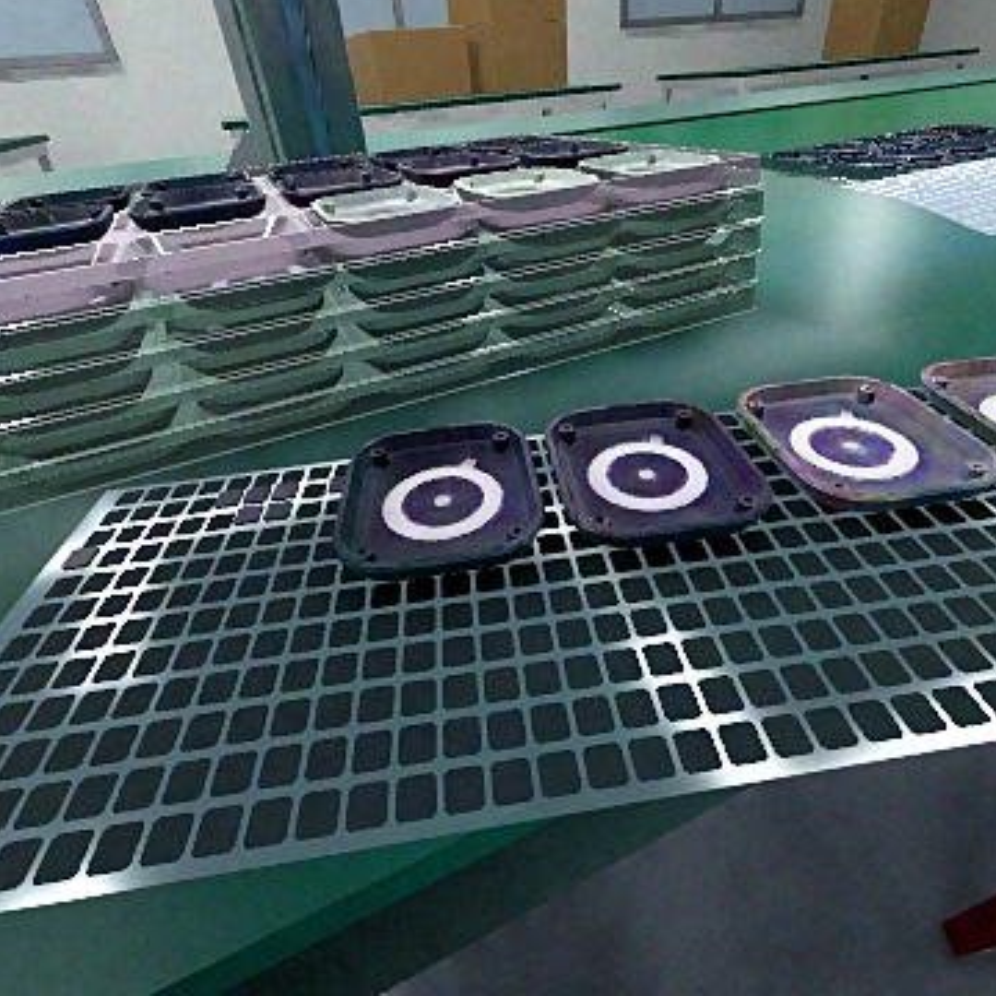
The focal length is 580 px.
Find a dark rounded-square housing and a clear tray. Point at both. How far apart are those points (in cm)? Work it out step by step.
Dark rounded-square housing: at (446, 480), depth ≈ 11.9 cm
Clear tray: at (164, 449), depth ≈ 13.6 cm
Gap across the image ≈ 6.9 cm
Depth gap = 13.6 − 11.9 = 1.7 cm
Straight-line distance = √(gap across the image² + depth gap²) = √(6.9² + 1.7²) = 7.1 cm
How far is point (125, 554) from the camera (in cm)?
11.0
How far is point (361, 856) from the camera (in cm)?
6.6
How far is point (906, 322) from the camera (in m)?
0.180
